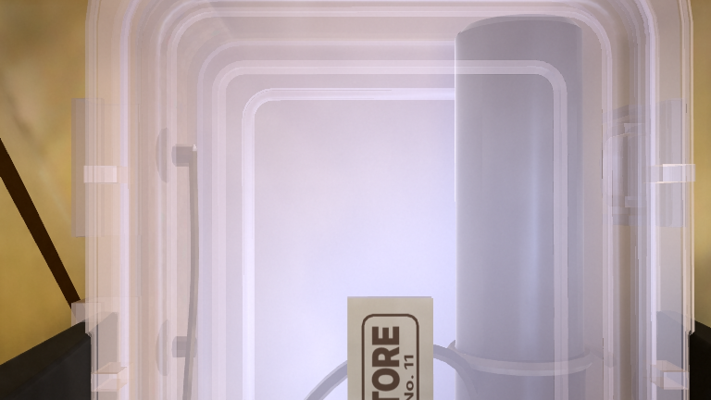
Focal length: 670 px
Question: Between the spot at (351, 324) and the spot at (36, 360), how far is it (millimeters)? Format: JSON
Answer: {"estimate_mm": 34}

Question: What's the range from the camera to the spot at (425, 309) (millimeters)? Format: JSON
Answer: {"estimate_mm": 78}

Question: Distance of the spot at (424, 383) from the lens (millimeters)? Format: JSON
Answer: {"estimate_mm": 78}

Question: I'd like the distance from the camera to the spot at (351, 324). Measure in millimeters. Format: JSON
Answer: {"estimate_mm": 78}

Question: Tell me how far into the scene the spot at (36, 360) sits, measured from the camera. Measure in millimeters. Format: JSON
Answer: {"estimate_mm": 68}

